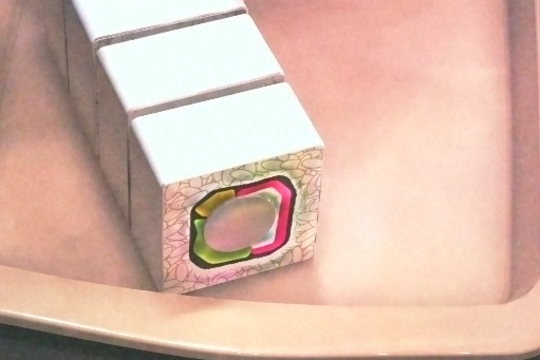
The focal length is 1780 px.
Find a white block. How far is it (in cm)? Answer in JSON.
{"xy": [187, 171], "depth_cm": 36.9}
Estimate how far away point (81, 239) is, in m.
0.406
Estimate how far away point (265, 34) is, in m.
0.456
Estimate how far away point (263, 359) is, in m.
0.375
